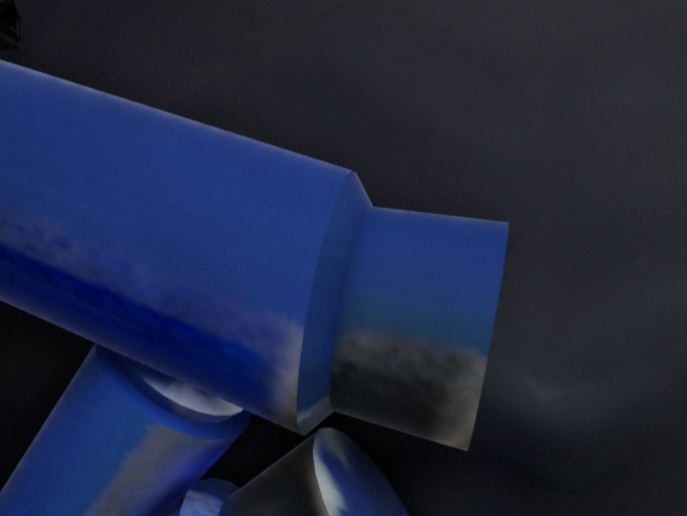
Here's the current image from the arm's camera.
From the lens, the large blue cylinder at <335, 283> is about 24.6 centimetres away.
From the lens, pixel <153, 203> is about 24.6 centimetres away.
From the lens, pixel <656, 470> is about 31.5 centimetres away.
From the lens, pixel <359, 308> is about 24.7 centimetres away.
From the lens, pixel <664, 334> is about 30.7 centimetres away.
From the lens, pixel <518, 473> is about 31.9 centimetres away.
